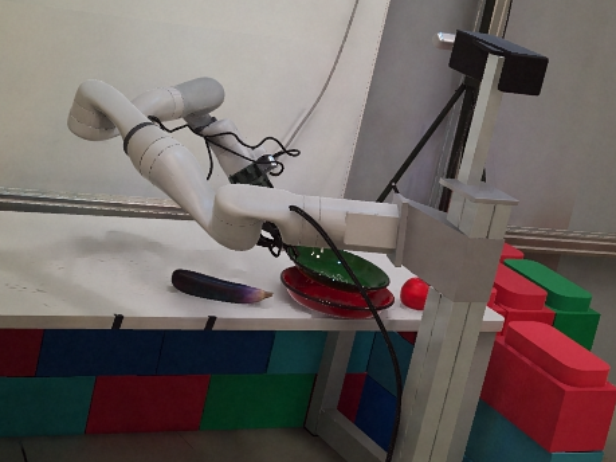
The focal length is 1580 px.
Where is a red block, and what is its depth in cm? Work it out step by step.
Pixel: (562, 379)
Opposite edges: (523, 431), (581, 346)
Size in pixels = √((581 − 523)² + (431 − 346)²) = 103 px
Real size ≈ 23.5 cm
Depth = focal length × real size / size in pixels = 1580 × 23.5 / 103 = 360.5 cm
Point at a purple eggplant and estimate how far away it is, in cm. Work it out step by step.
Pixel: (244, 296)
Opposite edges: (171, 278), (262, 300)
Size in pixels = √((262 − 171)² + (300 − 278)²) = 94 px
Real size ≈ 18.8 cm
Depth = focal length × real size / size in pixels = 1580 × 18.8 / 94 = 316.0 cm
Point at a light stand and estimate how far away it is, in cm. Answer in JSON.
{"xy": [452, 165], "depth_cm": 381.5}
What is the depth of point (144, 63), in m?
3.744
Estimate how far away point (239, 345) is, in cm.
387.8
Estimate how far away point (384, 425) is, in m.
4.032
